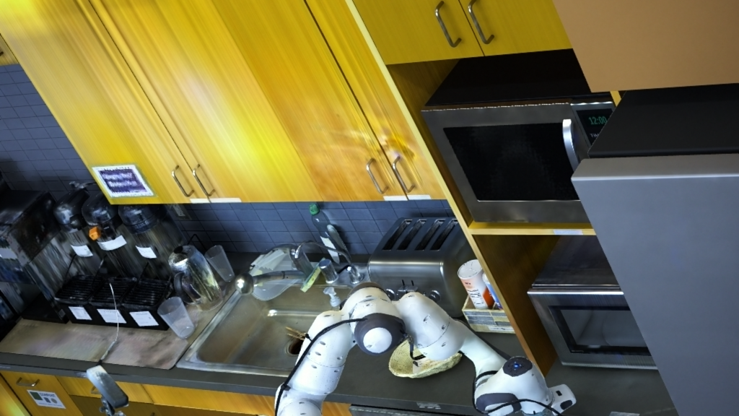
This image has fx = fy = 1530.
The depth of the cabinet door at <53, 35> is 14.6 ft.
The nearer to the camera, of point <354, 100> and the black rack at <101, 309>, is point <354, 100>.
From where the picture was taken, point <463, 154> is about 11.8 ft away.
The segment joining the cabinet door at <53, 35> and the black rack at <101, 309> has a length of 3.7 ft.
Relative to the camera, point <375, 318> sits at a depth of 11.6 ft.
Relative to the camera, point <545, 151> sits at a depth of 11.4 ft.
